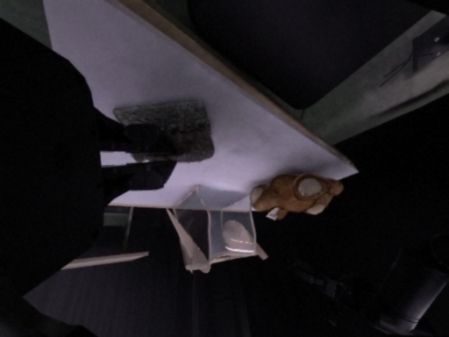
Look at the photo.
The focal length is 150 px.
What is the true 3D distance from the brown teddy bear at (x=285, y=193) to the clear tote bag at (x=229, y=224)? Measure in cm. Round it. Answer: around 20 cm
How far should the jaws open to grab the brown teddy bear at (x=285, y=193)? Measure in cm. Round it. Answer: around 12 cm
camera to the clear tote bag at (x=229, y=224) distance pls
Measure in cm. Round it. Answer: around 48 cm
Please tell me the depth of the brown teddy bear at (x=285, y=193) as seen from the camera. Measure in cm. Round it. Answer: around 43 cm
